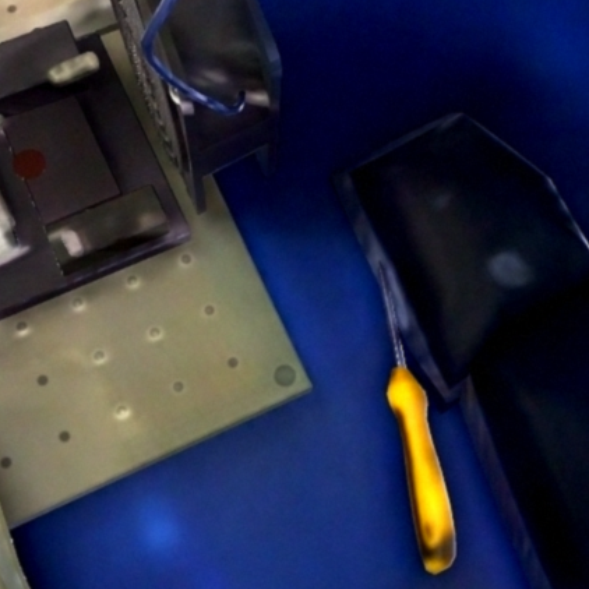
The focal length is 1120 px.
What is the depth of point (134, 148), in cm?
51.1
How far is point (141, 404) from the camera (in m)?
0.47
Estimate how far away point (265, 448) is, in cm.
48.0
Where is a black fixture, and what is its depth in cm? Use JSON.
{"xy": [38, 191], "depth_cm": 48.8}
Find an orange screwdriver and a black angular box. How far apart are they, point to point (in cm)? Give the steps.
Orange screwdriver: pixel (433, 504), depth: about 45.4 cm
Black angular box: pixel (476, 268), depth: about 48.3 cm
Gap across the image: about 9.7 cm
Depth gap = 48.3 - 45.4 = 2.9 cm
Total distance = sqrt(gap across the image^2 + depth gap^2) = sqrt(9.7^2 + 2.9^2) = 10.1 cm
